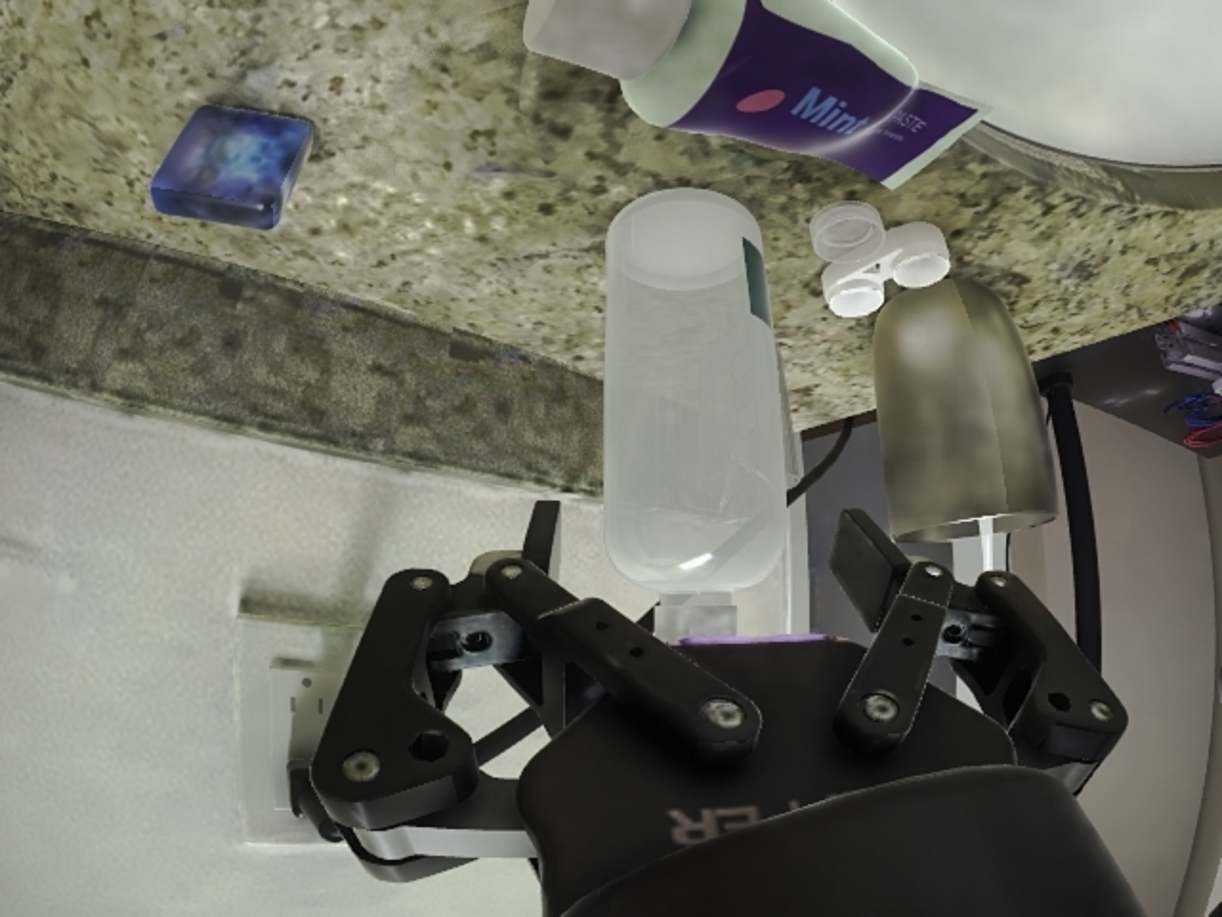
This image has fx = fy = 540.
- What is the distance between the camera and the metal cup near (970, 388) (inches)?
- approximately 7 inches
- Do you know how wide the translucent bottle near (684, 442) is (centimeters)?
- approximately 6 centimeters
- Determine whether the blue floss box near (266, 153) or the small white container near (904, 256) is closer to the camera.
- the blue floss box
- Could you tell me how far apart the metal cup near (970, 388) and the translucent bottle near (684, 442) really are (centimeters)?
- approximately 13 centimeters
